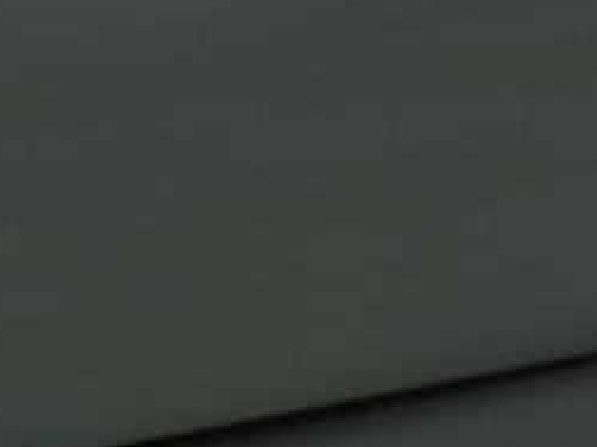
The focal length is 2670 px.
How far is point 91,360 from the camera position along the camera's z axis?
24.7 cm

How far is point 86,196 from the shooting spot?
244 mm

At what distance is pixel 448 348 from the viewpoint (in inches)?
10.15

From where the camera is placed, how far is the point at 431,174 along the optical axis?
254 millimetres

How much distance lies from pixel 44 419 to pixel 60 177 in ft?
0.075

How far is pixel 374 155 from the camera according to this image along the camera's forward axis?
0.252 metres

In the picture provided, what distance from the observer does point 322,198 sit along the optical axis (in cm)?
25.1

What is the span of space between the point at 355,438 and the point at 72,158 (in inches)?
1.49

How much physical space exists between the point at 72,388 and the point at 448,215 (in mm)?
40

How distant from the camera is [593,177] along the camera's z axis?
259 mm

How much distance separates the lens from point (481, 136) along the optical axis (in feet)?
0.836

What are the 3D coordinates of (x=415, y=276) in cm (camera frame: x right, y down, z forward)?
(1.1, 0.5, 25.5)

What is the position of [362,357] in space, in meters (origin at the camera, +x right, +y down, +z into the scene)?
(0.006, 0.013, 0.255)

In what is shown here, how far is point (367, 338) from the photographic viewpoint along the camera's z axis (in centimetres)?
25.5

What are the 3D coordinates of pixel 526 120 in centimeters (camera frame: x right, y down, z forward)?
(2.2, -1.0, 25.6)
